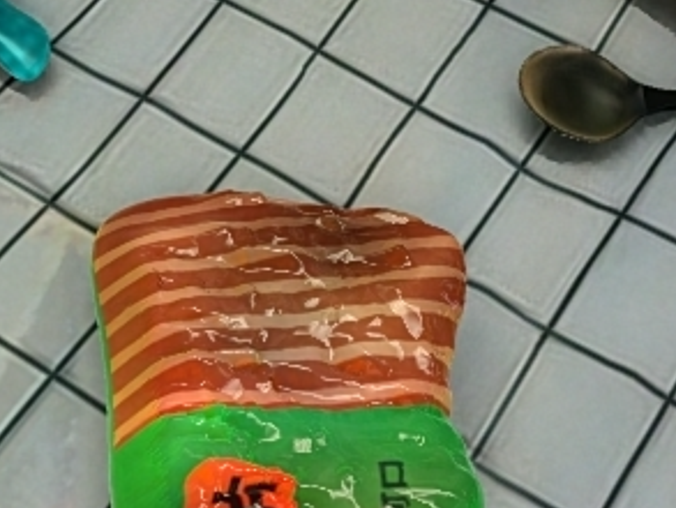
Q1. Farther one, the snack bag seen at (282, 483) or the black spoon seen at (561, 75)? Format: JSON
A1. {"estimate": "black spoon"}

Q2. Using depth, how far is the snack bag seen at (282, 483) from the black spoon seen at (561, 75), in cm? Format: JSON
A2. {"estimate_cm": 18.6}

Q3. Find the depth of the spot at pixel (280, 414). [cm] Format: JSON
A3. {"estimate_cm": 41.1}

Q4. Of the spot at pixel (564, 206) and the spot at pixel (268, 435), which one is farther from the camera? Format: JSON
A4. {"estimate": "spot at pixel (564, 206)"}

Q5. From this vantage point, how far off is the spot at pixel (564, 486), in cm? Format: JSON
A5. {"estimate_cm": 45.5}

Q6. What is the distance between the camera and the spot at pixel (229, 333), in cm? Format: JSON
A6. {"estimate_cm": 42.5}

